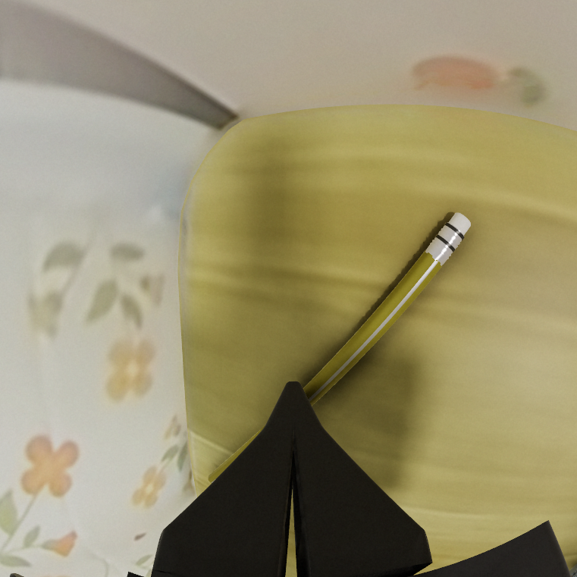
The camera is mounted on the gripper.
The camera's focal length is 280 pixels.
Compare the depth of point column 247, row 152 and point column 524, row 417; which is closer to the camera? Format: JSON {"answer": "point column 524, row 417"}
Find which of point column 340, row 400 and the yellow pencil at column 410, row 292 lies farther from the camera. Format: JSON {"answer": "point column 340, row 400"}
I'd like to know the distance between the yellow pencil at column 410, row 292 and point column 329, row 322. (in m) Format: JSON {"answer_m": 0.033}
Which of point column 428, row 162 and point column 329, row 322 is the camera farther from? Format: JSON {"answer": "point column 329, row 322"}
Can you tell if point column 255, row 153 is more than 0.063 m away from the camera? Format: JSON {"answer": true}
